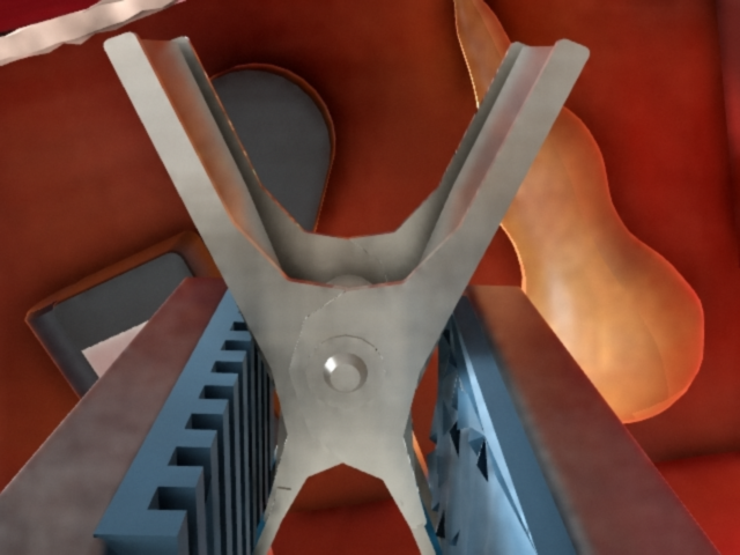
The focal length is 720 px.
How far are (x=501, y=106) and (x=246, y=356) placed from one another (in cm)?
3.1

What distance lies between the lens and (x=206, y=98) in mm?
67

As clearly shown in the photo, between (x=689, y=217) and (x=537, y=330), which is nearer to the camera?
(x=537, y=330)

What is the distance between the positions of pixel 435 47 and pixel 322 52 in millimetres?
33

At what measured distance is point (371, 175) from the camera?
222 millimetres

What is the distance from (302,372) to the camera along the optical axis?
0.058 m

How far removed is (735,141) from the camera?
0.694 ft

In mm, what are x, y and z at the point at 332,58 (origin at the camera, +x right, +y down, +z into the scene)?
(-11, -64, 210)

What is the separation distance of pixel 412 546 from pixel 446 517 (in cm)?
18.9

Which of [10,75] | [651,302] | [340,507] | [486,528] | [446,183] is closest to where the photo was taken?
[486,528]

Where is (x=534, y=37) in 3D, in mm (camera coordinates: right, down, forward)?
(47, -69, 207)

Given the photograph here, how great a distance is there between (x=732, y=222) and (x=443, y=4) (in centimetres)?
11.3

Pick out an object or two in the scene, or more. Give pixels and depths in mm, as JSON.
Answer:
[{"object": "metal clip", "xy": [357, 326], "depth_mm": 57}]

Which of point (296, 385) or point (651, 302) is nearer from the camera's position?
point (296, 385)

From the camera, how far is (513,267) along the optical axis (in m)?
0.232

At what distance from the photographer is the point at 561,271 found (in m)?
0.194

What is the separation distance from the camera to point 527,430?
0.152 feet

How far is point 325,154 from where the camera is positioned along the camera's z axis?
0.674 ft
